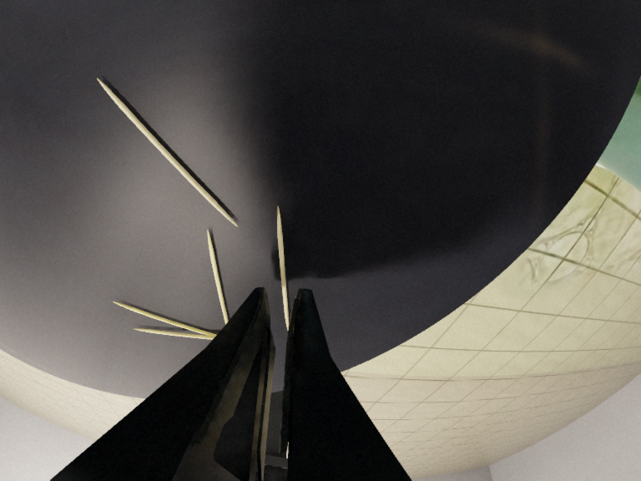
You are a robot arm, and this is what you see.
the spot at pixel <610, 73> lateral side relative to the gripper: Right
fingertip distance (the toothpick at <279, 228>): 2.5 centimetres
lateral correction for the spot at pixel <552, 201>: Right
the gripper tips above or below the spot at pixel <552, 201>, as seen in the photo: Below
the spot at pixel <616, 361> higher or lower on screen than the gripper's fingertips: Lower
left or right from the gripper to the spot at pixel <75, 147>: Left
